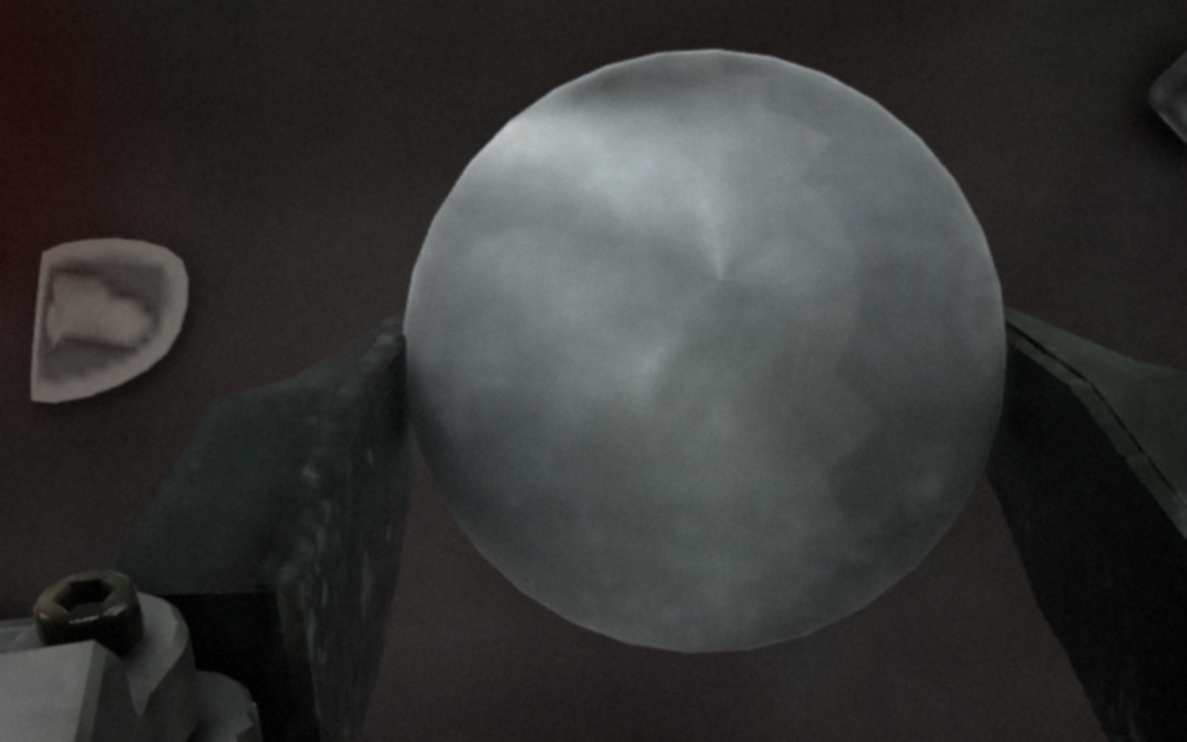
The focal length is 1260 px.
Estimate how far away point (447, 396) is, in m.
0.10
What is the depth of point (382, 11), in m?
0.23
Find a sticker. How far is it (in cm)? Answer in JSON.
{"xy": [129, 305], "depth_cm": 21.8}
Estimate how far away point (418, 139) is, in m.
0.22
